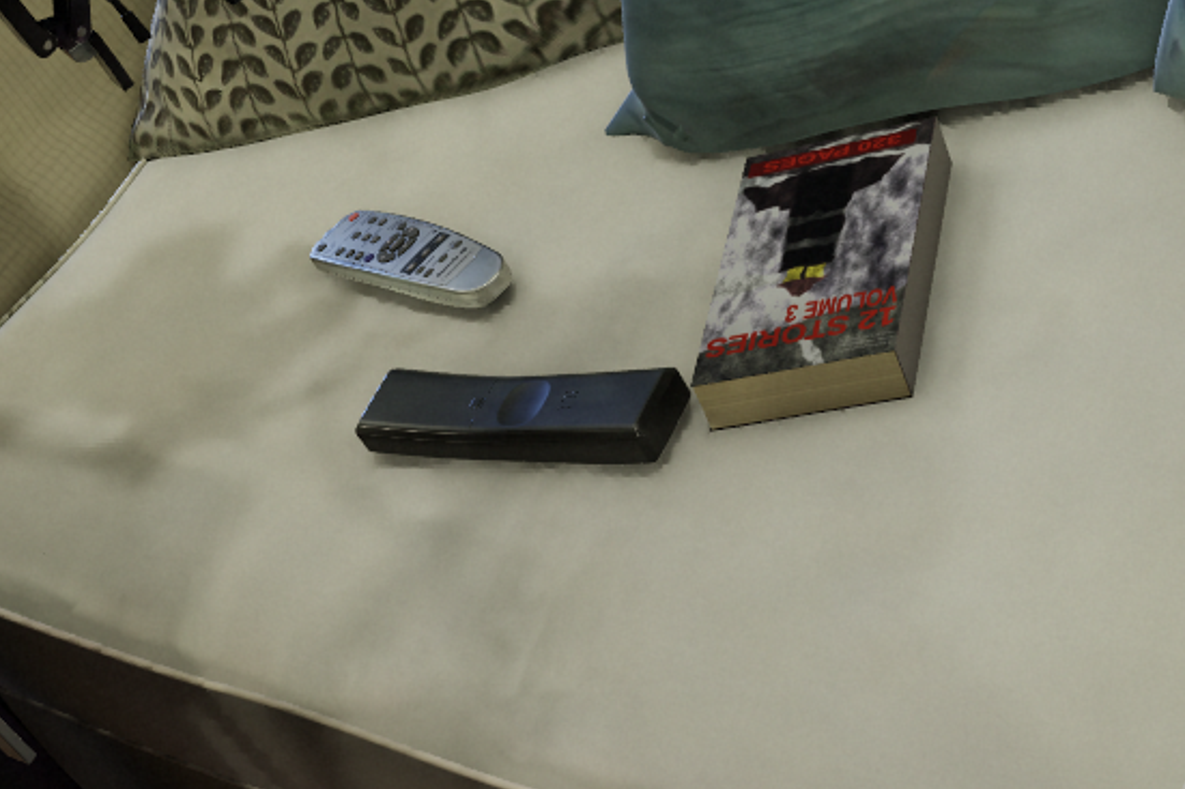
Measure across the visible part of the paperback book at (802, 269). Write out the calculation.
Real span ≈ 10.9 cm
Edges: (722, 256), (931, 292)
Apparent span = √((931 − 722)² + (292 − 256)²) = 212 px
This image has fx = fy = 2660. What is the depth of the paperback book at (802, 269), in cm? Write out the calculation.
Depth = focal length × real span / apparent span = 2660 × 10.9 / 212 = 136.8 cm
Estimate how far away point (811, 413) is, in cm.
127.7
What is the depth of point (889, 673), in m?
1.154
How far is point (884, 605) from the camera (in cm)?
117.7
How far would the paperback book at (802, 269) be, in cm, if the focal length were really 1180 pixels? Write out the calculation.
Depth = focal length × real span / apparent span = 1180 × 10.9 / 212 = 60.7 cm
